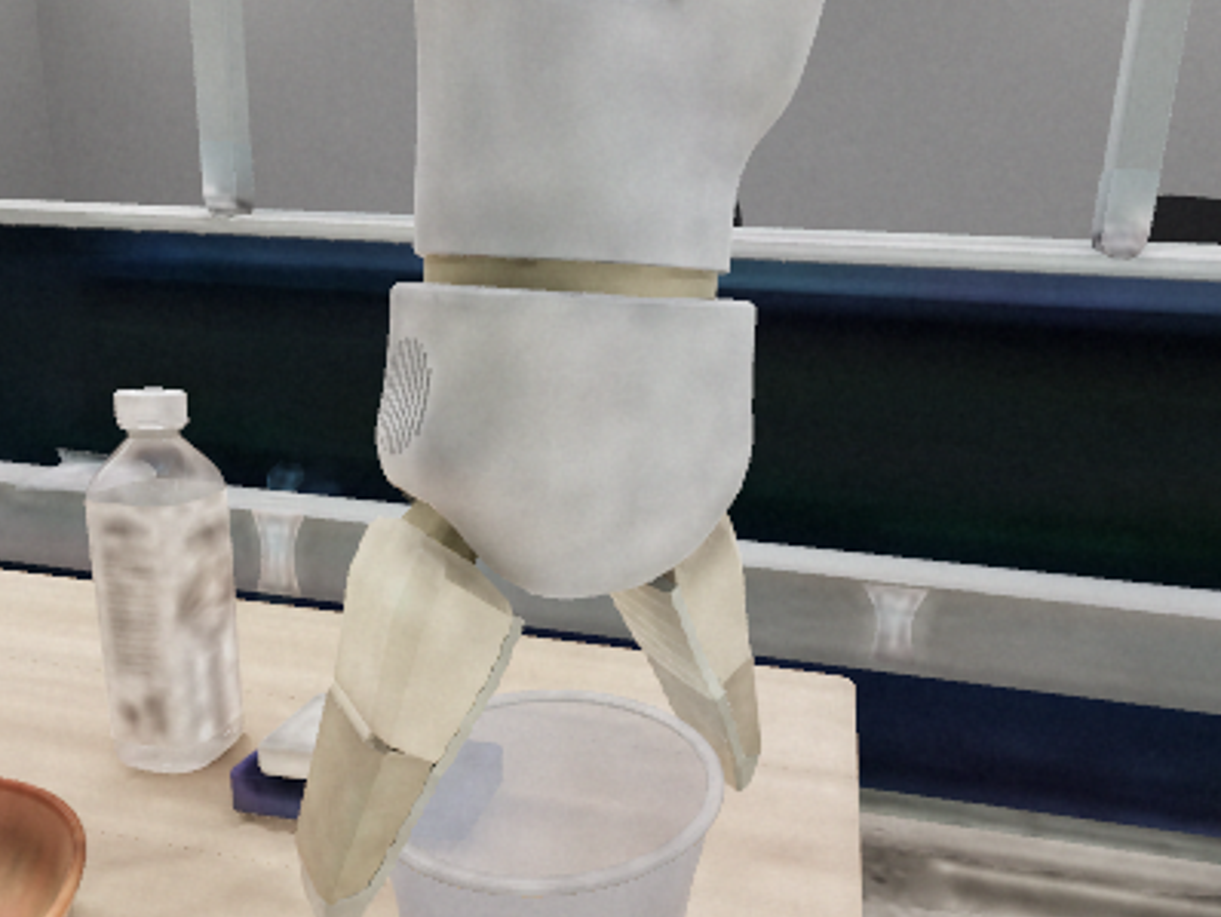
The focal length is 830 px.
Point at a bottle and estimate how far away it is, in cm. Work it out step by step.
Position in the image: (161, 679)
Edges: (151, 426), (177, 772)
Size in the image = √((177 − 151)² + (772 − 426)²) = 347 px
Real size ≈ 20.0 cm
Depth = focal length × real size ÷ size in the image = 830 × 20.0 ÷ 347 = 47.8 cm
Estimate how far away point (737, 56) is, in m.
0.18
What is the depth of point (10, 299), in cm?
133.7
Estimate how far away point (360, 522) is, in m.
1.07
